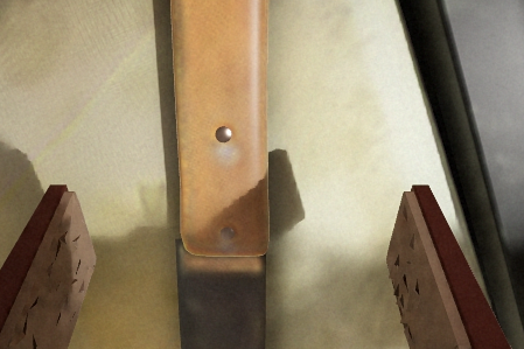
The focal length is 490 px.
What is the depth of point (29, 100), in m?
0.143
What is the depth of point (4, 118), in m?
0.145
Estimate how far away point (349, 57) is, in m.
0.140
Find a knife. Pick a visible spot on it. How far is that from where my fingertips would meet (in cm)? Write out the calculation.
Where the fingertips would meet: pixel (240, 226), depth ≈ 11.3 cm
Knife: pixel (225, 21), depth ≈ 12.5 cm
Forward = object depth - fingertip depth = 12.5 - 11.3 = 1.2 cm
Right of the fingertips ≈ -0.4 cm
Down from the fingertips ≈ -5.1 cm
Distance = sqrt(forward^2 + right^2 + down^2) = sqrt(1.2^2 + (-0.4)^2 + (-5.1)^2) = 5.3 cm
